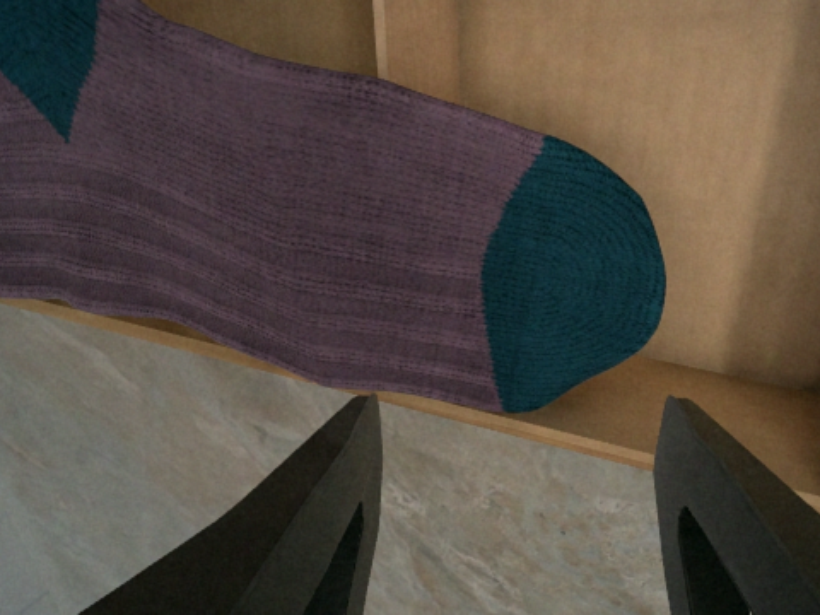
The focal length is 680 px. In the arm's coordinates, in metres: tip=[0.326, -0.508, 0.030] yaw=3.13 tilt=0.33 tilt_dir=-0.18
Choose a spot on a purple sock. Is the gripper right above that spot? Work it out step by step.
Purple sock: pixel (363, 207)
Where the gripper would land: (612, 248)
Gap right in the image ≈ -0.053 m
Gap up in the image ≈ 0.008 m
Image right, in the arm's axes = (cos(yaw), sin(yaw)) = (cos(3.13), sin(3.13)) = (-1.000, 0.012)
Image up, in the arm's axes = (-sin(yaw), cos(yaw)) = (-0.012, -1.000)
Move = gap right × image right + gap up × image up = -0.053 × (-1.000, 0.012) + 0.008 × (-0.012, -1.000) = (0.053, -0.009) m
New position = tip + move = (0.326, -0.508) + (0.053, -0.009) = (0.379, -0.517) m
Length of the move = √(0.053² + (-0.009)²) = 0.054 m
Lined up (within 0.02 m)? 0.054 ≥ 0.02, so no
